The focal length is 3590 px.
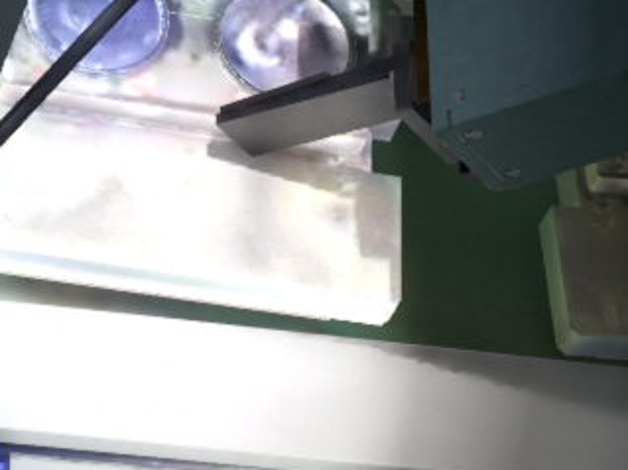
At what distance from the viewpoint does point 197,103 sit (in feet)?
3.899

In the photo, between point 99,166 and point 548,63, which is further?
point 99,166

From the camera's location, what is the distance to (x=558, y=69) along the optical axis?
3.616 ft

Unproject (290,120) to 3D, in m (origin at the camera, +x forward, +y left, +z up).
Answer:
(1.174, 0.008, 0.037)

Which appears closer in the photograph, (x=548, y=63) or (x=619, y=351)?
(x=548, y=63)

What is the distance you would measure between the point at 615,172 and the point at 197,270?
6.18 inches

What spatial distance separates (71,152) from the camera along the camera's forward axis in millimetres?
1177

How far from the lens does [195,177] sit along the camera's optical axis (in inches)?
46.66

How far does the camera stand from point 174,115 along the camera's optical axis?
1.188 metres

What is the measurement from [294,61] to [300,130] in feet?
0.115

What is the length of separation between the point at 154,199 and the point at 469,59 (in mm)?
123

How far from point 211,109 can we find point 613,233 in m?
0.147

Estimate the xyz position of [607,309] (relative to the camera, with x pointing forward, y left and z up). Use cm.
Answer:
(121.0, -9.9, -2.5)

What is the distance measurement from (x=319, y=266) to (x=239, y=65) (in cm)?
7.4

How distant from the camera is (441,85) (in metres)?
1.123

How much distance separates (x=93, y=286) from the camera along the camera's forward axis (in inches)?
46.53

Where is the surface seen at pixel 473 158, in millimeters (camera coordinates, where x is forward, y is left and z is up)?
(1130, -50, 24)

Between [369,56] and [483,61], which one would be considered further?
[369,56]

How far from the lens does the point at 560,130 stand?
3.666 ft

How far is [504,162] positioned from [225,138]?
11.0 centimetres

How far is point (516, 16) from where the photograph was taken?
1120mm
